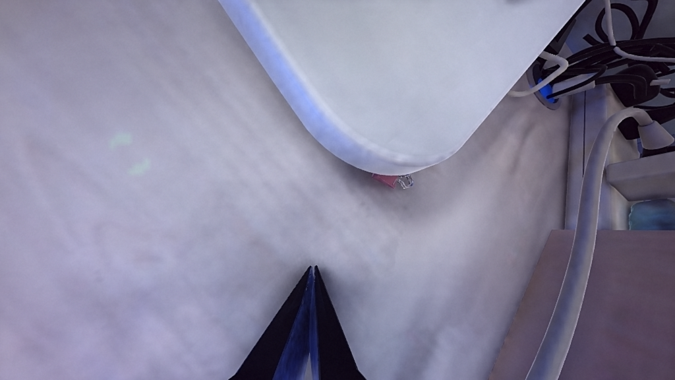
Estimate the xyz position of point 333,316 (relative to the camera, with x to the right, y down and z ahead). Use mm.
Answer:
(-1, 44, 70)

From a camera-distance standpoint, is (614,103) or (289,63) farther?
(614,103)

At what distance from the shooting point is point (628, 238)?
5.66 inches

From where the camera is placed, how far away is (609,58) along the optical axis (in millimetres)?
226

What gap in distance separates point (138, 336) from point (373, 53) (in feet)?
0.47

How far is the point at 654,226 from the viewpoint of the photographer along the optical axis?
0.526ft

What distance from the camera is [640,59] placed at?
19.8 cm

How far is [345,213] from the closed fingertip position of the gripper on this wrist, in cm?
3.9

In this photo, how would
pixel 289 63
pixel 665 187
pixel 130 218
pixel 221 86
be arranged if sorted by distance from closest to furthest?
1. pixel 289 63
2. pixel 130 218
3. pixel 221 86
4. pixel 665 187

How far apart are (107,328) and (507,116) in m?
0.32

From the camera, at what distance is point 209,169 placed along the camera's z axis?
0.10m

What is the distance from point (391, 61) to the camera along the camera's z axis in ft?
0.25

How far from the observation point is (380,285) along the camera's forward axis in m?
0.12

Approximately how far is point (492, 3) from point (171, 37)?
180mm

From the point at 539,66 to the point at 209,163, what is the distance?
38.2cm

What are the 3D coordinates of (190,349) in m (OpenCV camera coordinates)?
(-0.061, 0.067, 0.083)

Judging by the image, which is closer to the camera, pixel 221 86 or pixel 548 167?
pixel 221 86

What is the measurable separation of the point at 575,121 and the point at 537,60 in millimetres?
88

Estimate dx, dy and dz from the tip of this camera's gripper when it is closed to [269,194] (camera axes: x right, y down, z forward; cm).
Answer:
(-2.4, -4.2, 0.4)

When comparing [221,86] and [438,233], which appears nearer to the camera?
[221,86]

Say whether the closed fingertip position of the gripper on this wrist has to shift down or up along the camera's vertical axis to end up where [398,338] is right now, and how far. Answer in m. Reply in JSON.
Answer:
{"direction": "down", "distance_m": 0.041}

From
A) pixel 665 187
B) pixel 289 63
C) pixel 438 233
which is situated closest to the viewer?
pixel 289 63

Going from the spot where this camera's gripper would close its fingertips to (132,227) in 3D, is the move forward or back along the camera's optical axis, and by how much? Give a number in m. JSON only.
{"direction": "back", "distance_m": 0.018}

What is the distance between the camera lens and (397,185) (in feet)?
0.45

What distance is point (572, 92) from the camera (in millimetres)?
229

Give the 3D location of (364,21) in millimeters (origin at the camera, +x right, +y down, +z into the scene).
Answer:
(10, -64, 76)

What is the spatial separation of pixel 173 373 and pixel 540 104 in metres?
0.39
